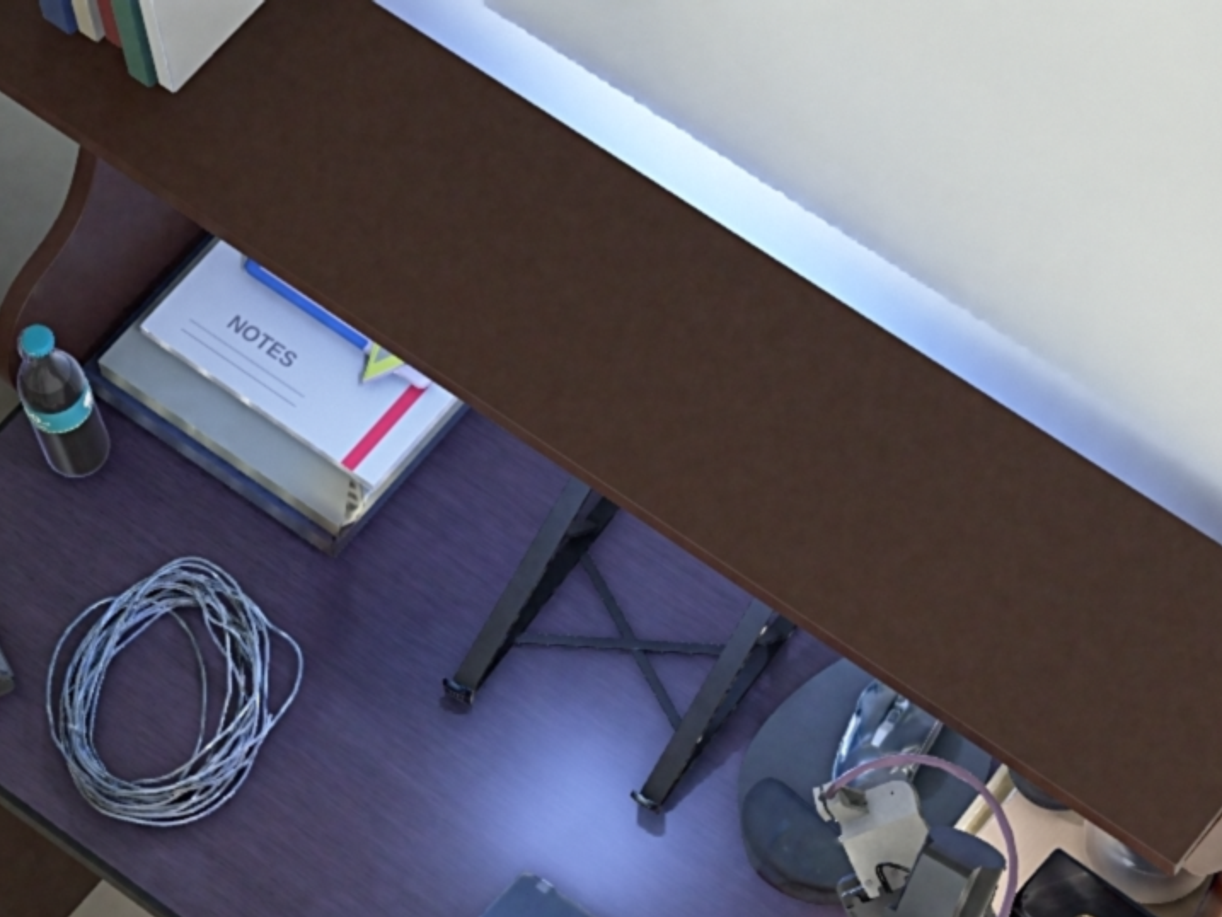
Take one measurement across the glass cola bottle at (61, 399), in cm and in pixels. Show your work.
Actual size ≈ 5.5 cm
Opposite edges: (27, 413), (90, 388)
Size in the image = √((90 - 27)² + (413 - 388)²) = 68 px
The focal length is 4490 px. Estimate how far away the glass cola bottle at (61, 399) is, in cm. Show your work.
Distance from the camera = focal length × actual size / size in the image = 4490 × 5.5 / 68 = 363.2 cm
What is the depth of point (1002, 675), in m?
3.050
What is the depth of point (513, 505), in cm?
370.2
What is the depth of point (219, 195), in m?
3.242
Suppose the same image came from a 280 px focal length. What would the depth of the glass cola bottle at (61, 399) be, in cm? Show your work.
Distance from the camera = focal length × actual size / size in the image = 280 × 5.5 / 68 = 22.6 cm
